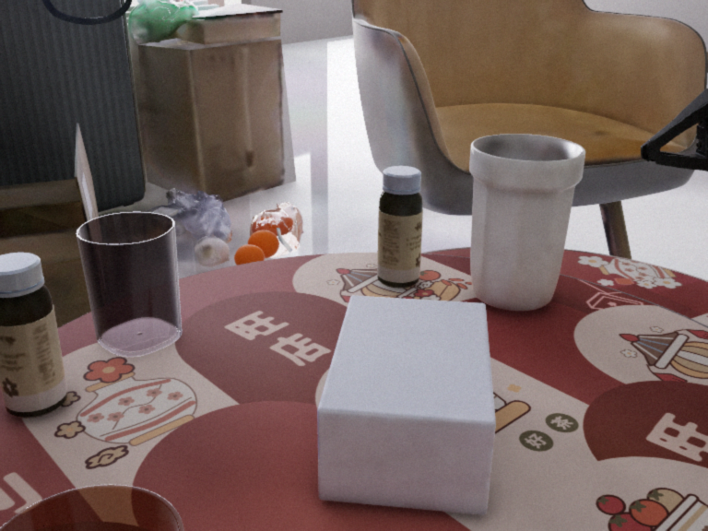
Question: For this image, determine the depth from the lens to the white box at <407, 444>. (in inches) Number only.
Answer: 14.8

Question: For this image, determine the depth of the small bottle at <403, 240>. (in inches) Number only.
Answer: 24.8

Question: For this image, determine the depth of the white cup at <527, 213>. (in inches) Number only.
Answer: 22.3

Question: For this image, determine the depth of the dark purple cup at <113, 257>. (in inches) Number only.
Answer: 19.7

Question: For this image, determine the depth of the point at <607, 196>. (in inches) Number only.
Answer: 43.7

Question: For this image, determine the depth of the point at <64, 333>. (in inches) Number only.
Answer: 22.4

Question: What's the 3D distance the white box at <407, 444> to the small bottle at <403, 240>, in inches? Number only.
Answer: 11.0

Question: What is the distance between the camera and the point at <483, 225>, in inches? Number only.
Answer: 23.2

